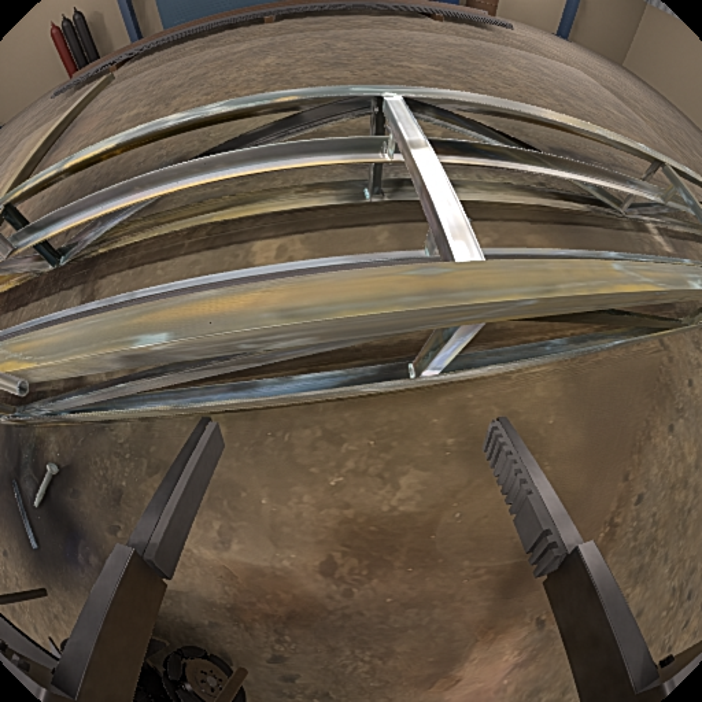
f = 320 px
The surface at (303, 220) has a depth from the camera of 82 cm.
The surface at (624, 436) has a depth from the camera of 58 cm.
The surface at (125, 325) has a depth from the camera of 28 cm.
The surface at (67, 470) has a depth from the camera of 55 cm.
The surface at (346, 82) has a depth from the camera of 123 cm.
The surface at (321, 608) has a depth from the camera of 47 cm.
